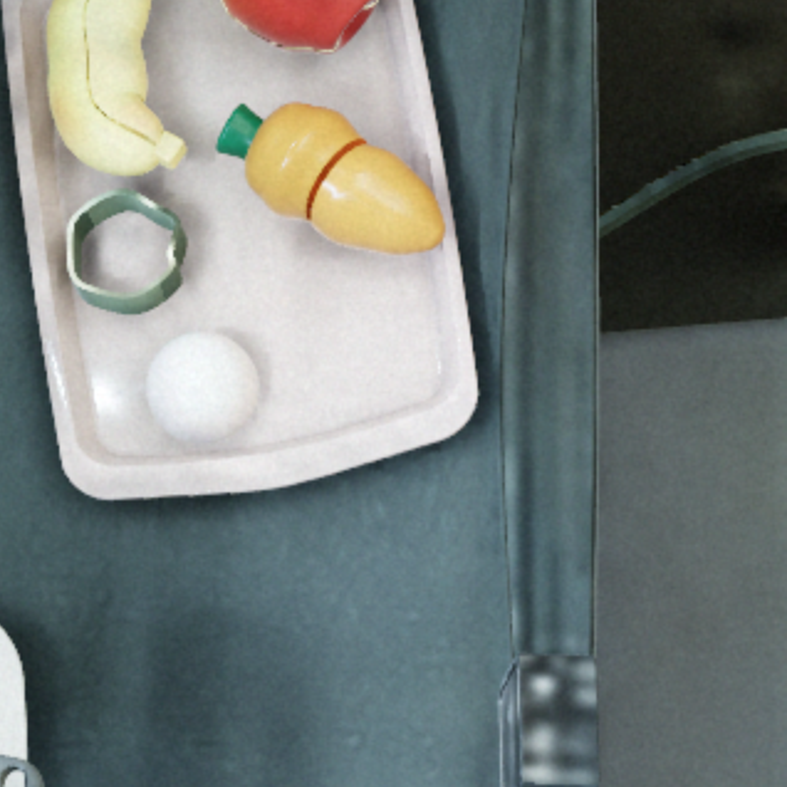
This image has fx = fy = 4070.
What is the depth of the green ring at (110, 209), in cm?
146.5
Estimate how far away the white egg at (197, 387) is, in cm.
144.1
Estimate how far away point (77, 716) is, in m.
1.419
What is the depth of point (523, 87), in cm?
147.2
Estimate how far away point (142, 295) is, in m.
1.451
